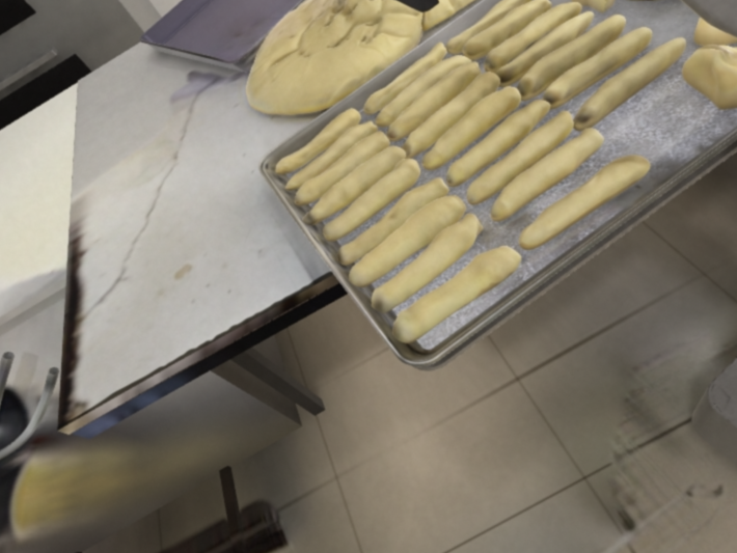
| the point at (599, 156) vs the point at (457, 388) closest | The point at (599, 156) |
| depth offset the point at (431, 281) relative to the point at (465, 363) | -95 centimetres |
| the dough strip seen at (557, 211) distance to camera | 46 centimetres |
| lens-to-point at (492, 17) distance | 69 centimetres |
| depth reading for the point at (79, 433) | 65 centimetres |
